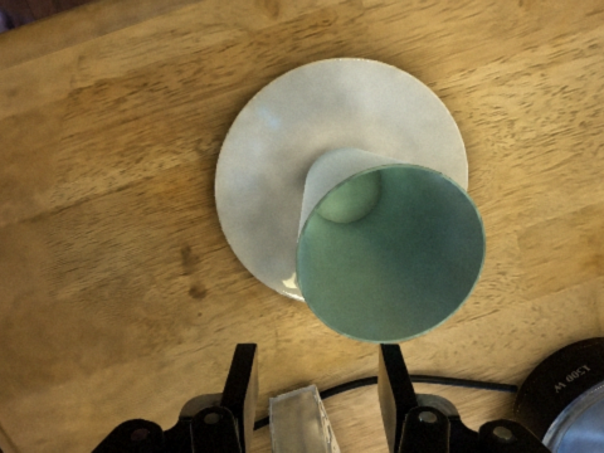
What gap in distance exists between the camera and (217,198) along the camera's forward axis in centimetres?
32.3

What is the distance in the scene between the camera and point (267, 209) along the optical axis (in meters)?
0.343

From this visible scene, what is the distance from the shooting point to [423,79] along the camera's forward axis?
32.8 centimetres

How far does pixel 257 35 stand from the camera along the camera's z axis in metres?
0.309

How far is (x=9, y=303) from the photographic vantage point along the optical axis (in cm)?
35.4

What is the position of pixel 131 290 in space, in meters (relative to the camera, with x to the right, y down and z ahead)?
(-0.124, 0.046, 0.359)

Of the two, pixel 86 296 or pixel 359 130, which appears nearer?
pixel 359 130

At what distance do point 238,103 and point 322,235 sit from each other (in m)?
0.103

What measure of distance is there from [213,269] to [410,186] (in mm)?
157

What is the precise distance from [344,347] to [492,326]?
0.405ft

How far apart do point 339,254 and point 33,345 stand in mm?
240

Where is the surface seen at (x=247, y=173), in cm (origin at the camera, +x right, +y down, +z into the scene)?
(-3.6, -3.6, 32.8)

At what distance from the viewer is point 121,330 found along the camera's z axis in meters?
0.369

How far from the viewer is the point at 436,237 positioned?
0.881 ft

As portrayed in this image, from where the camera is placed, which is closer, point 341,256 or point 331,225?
point 341,256

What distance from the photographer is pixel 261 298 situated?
1.218 ft

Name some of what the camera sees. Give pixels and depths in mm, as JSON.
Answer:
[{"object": "white napkin holder", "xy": [313, 389], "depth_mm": 389}, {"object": "light green cup", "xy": [376, 263], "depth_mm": 298}, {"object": "black power cord", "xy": [481, 385], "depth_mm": 403}]

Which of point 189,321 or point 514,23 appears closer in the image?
point 514,23
